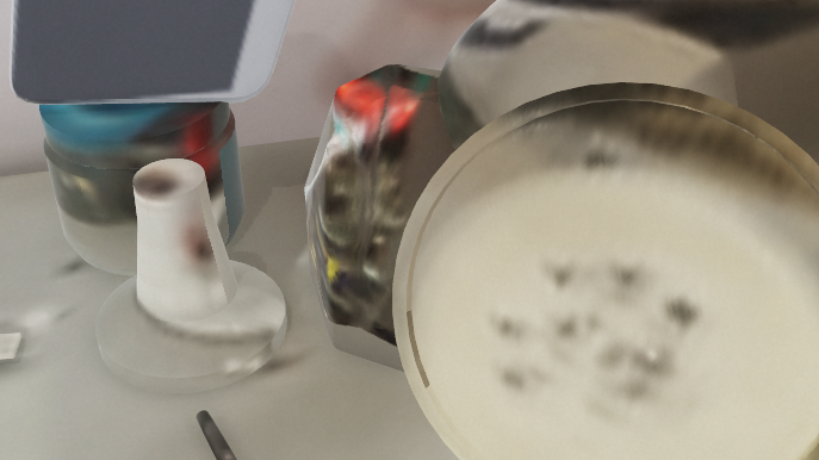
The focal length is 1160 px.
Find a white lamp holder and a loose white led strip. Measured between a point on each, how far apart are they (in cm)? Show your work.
White lamp holder: pixel (233, 315), depth ≈ 55.1 cm
Loose white led strip: pixel (5, 342), depth ≈ 56.5 cm
Offset in the image plane ≈ 11.3 cm
Depth offset = 56.5 - 55.1 = 1.4 cm
Total distance = √(offset in the image plane² + depth offset²) = √(11.3² + 1.4²) = 11.4 cm
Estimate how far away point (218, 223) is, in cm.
61.3
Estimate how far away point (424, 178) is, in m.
0.541
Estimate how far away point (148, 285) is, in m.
0.540
